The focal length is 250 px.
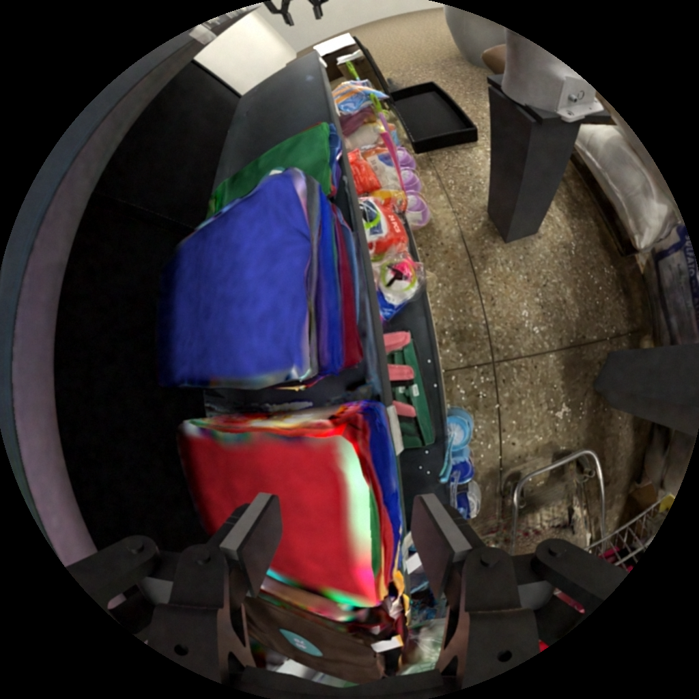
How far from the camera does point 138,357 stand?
34.7 cm

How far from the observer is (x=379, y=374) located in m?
0.306

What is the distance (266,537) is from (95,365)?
45.6 centimetres

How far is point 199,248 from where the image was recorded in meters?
0.282

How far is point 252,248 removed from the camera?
22.6 centimetres

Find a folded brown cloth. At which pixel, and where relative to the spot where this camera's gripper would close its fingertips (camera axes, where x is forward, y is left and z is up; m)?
(276, 616), offset (0.099, 0.095, -0.286)

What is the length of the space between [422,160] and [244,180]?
0.792 m

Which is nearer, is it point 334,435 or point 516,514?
point 334,435

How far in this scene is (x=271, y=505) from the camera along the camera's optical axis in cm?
7.1

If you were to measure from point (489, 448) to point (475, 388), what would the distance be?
0.211 m

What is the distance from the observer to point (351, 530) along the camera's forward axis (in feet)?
0.611

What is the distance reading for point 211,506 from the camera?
0.282m

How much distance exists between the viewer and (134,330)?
345 mm

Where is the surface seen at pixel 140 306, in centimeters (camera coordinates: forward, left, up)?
(36.1, 41.2, 8.4)

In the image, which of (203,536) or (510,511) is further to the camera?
(510,511)

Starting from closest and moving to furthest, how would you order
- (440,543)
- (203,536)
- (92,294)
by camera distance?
(440,543)
(92,294)
(203,536)

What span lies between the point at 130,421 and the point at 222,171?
0.689m

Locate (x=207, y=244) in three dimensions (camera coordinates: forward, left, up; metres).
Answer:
(0.268, 0.187, 0.139)
